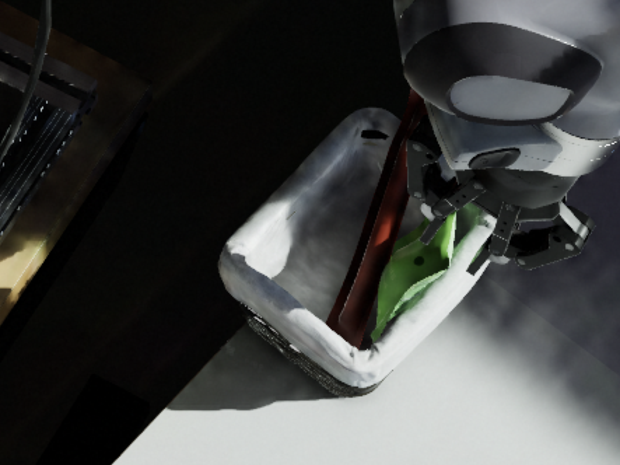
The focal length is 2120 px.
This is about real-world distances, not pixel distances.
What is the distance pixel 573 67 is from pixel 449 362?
0.469 metres

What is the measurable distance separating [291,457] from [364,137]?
0.820 ft

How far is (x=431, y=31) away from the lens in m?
1.181

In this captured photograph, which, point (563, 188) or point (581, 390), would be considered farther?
point (581, 390)

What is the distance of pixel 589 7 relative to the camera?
117.6cm

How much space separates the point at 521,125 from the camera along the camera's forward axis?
48.23 inches

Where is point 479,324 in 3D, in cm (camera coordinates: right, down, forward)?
(13.1, 7.1, 163.2)

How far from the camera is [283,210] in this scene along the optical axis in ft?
5.142

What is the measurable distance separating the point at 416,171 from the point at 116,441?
1.019m

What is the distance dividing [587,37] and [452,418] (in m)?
0.482

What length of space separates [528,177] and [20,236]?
477 millimetres

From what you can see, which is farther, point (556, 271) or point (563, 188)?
point (556, 271)

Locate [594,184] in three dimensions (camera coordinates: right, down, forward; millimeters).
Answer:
(228, -39, 1695)

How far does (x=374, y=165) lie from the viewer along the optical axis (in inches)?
64.90

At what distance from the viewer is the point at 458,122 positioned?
127.8cm

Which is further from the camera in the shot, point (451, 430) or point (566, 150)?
point (451, 430)

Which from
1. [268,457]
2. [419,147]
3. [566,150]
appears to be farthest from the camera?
[268,457]

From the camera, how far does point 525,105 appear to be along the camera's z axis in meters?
1.210

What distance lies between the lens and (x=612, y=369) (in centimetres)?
162.2

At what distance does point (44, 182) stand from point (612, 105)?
57.0 centimetres

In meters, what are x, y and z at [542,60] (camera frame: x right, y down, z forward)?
(0.130, -0.096, 1.182)

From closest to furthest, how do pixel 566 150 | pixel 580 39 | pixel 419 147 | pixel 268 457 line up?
pixel 580 39
pixel 566 150
pixel 419 147
pixel 268 457

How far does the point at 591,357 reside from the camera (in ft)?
5.332
